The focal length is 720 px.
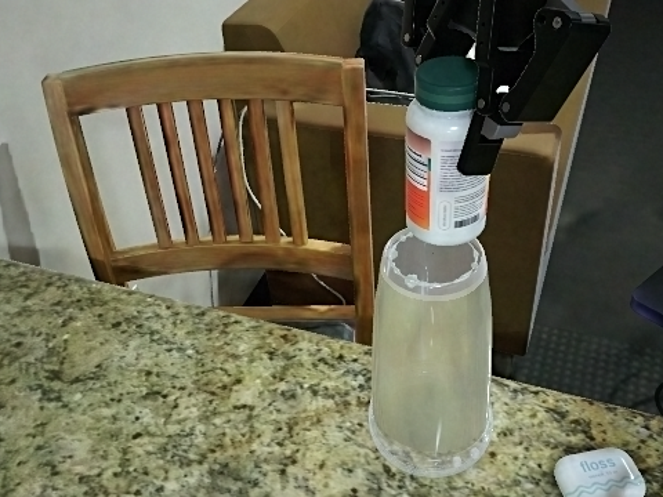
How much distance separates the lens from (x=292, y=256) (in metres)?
1.18

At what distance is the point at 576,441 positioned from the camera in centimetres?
57.9

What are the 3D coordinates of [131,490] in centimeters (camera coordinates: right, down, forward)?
(-16.0, 19.5, 57.3)

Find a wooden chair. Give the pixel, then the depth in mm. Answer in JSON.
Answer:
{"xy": [102, 89], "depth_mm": 1035}

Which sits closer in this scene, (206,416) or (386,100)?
(206,416)

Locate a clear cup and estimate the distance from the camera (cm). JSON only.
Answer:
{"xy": [449, 315], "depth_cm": 46.4}

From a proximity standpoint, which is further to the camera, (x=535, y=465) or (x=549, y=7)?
(x=535, y=465)

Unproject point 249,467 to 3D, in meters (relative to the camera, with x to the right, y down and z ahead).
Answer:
(-0.067, 0.178, 0.582)

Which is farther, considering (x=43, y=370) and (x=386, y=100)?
(x=386, y=100)

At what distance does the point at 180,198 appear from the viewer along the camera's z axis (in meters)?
1.14

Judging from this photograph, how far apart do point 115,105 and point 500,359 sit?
49.22 inches

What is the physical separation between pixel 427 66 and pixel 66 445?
1.453ft

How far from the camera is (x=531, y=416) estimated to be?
1.970 ft

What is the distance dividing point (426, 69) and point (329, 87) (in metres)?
0.62

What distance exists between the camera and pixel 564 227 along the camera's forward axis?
7.546 feet

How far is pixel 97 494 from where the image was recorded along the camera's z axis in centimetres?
57.2

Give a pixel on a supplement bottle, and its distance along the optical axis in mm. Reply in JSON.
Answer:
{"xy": [456, 213], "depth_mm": 426}

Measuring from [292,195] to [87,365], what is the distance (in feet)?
1.67

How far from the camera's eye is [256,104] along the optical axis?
104.6 centimetres

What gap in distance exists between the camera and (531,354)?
1.91 m
